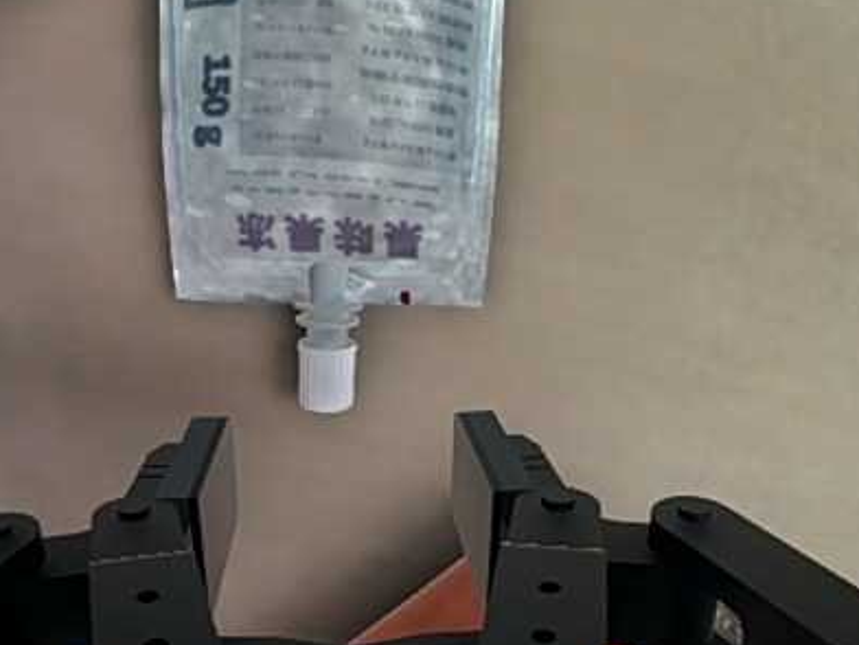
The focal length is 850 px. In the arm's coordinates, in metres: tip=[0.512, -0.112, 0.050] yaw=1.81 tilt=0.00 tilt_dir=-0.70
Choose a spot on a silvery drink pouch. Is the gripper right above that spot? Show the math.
Silvery drink pouch: at (384, 102)
Where the gripper would land: (342, 372)
Gap right in the picture ≈ 0.012 m
Gap up in the picture ≈ 0.066 m
Picture right, in the arm's axes = (cos(yaw), sin(yaw)) = (cos(1.81), sin(1.81)) = (-0.237, 0.972)
Picture up, in the arm's axes = (-sin(yaw), cos(yaw)) = (-0.972, -0.237)
Move = gap right × picture right + gap up × picture up = 0.012 × (-0.237, 0.972) + 0.066 × (-0.972, -0.237) = (-0.067, -0.004) m
Goal = tip + move = (0.512, -0.112) + (-0.067, -0.004) = (0.445, -0.116) m
Length of the move = √((-0.067)² + (-0.004)²) = 0.067 m
Lined up (within 0.02 m)? 0.067 ≥ 0.02, so no
